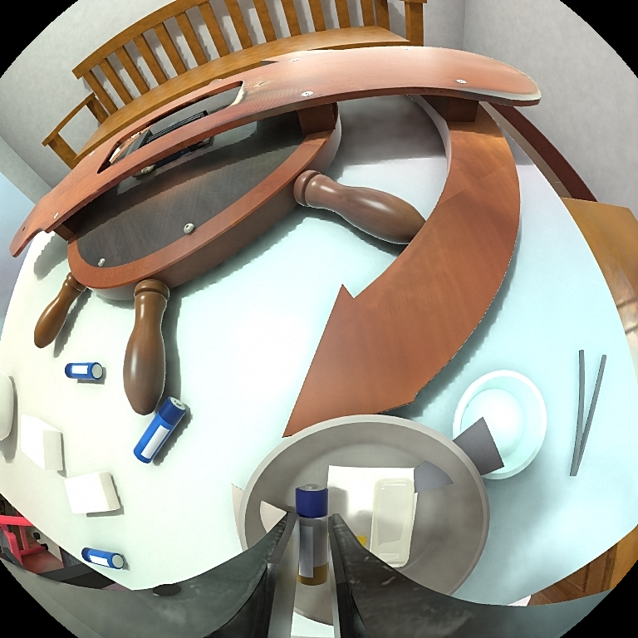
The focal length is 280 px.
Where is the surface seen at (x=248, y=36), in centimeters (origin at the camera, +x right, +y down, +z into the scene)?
(-38.6, -155.5, 90.2)

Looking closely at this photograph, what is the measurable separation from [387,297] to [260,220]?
100 millimetres

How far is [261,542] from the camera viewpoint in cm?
5.9

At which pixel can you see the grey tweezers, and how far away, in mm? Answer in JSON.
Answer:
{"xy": [578, 450], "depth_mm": 96}

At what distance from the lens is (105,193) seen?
0.757 ft

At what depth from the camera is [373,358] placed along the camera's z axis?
119 millimetres

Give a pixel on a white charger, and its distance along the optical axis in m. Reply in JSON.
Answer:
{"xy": [48, 444], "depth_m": 0.142}

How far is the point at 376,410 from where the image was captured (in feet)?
0.364

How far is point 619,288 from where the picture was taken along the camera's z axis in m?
0.293

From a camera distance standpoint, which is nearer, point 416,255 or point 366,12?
point 416,255

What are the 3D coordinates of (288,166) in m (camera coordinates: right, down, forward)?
(-0.021, -0.107, 0.172)

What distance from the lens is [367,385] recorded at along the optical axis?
116 mm

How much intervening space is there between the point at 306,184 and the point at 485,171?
0.126m

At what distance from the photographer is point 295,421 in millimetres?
115

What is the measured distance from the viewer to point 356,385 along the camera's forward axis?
116 mm

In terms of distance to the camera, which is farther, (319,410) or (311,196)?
(311,196)

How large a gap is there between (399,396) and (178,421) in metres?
0.127

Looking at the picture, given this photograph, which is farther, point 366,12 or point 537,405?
point 366,12

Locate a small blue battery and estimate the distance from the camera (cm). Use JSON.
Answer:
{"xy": [75, 370], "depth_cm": 16.4}

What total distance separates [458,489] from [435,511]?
22 mm
